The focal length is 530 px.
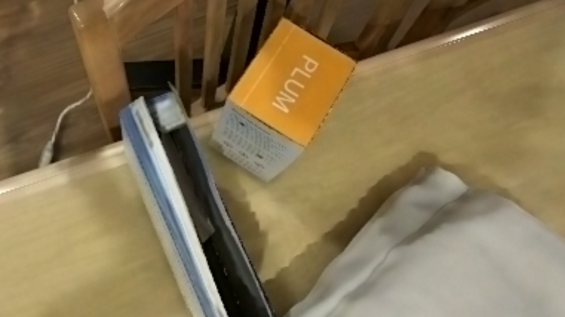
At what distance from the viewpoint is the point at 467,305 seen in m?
0.435

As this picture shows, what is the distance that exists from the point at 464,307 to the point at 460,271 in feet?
0.088

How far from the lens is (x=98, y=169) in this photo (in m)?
0.490

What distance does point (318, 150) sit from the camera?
55.2 centimetres

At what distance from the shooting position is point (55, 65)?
1254 millimetres

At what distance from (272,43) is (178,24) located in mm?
165

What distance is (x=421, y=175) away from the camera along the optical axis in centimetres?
53.3

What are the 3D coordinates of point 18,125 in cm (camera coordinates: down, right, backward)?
(-8.1, -64.2, -119.4)

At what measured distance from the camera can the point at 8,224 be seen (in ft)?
1.494

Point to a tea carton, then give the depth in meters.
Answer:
[315,67], 0.423 meters

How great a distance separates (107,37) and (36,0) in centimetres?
101.9

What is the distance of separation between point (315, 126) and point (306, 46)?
66 millimetres

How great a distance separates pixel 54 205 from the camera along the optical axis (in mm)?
470

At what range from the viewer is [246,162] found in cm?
50.7

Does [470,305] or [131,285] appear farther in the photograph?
[131,285]

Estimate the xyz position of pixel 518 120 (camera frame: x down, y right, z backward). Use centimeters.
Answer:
(-4.1, 24.5, -61.9)
